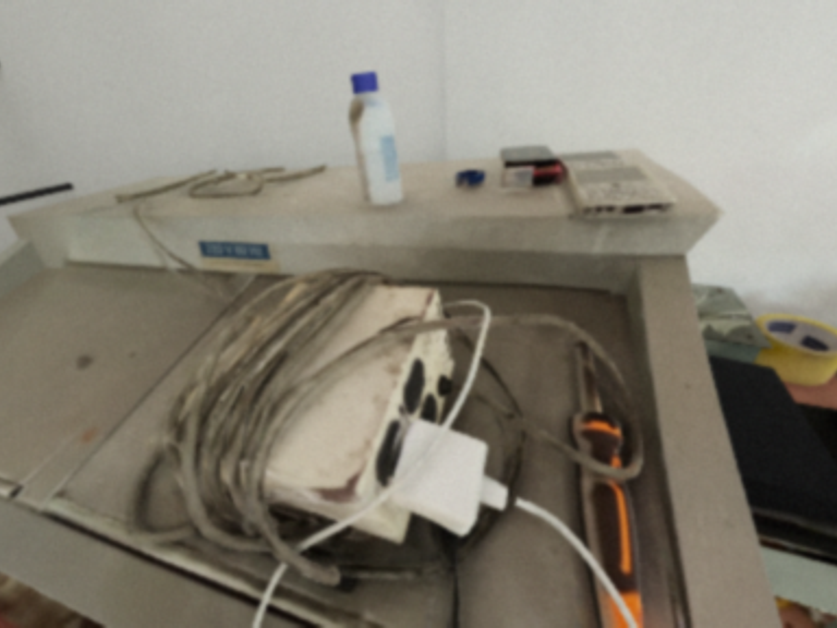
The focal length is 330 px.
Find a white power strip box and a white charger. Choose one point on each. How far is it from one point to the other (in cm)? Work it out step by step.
White power strip box: pixel (343, 419), depth ≈ 17.9 cm
White charger: pixel (421, 480), depth ≈ 16.4 cm
Difference across the image ≈ 4.9 cm
Depth difference = 17.9 − 16.4 = 1.5 cm
Distance = √(difference across the image² + depth difference²) = √(4.9² + 1.5²) = 5.1 cm
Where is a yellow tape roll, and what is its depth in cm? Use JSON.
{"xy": [796, 358], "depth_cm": 46.0}
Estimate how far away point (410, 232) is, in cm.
37.3
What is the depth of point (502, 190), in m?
0.403
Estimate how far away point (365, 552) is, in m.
0.226
